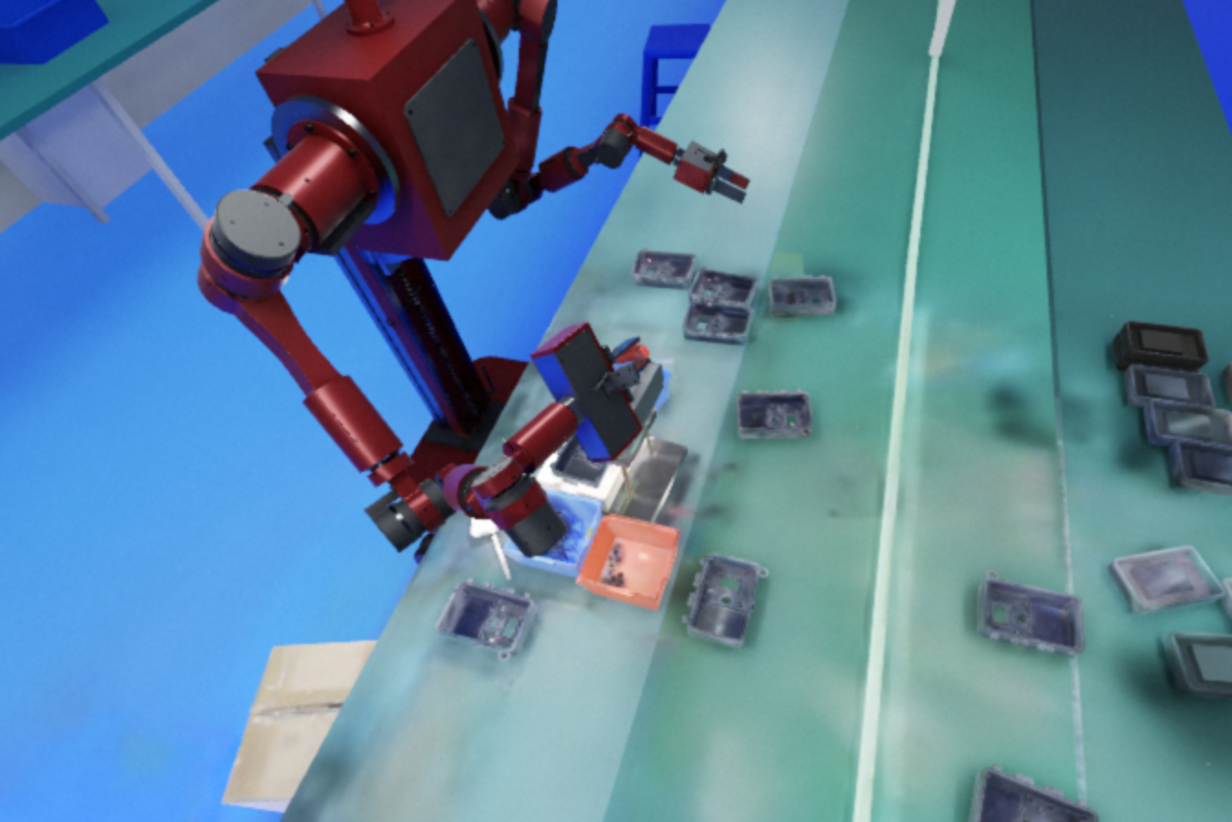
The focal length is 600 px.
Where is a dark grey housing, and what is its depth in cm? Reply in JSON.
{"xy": [752, 404], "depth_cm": 118.5}
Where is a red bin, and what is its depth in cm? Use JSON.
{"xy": [655, 544], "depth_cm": 102.6}
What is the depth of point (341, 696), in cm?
134.7
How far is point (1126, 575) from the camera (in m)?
0.938
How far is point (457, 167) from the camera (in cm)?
97.0
